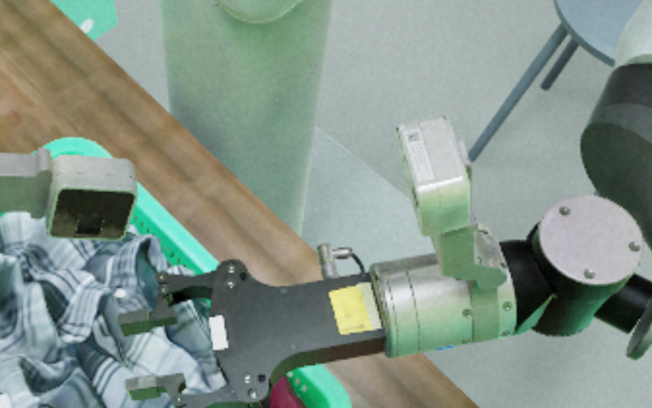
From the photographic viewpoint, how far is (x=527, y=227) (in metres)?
1.75

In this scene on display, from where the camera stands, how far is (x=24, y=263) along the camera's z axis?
66.6 cm

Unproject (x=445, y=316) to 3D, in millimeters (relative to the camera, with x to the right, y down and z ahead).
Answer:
(67, 63, 497)

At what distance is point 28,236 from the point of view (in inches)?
28.47

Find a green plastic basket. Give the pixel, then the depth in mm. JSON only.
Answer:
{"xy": [331, 397], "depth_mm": 638}

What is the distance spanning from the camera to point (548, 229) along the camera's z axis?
0.50 m

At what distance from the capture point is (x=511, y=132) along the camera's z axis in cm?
187.4

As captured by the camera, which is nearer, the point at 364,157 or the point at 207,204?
the point at 207,204

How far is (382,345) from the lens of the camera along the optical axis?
511 mm

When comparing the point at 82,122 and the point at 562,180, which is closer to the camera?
the point at 82,122

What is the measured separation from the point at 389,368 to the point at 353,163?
72.4cm

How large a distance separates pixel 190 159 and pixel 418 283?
1.395ft

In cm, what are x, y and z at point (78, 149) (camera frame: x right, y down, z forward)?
(-20.8, -4.6, 73.3)

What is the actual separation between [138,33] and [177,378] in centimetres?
154.5

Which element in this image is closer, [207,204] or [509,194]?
[207,204]

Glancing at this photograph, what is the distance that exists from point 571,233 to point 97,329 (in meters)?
0.35

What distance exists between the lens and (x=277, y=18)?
0.78 m

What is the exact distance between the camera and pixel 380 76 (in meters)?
1.92
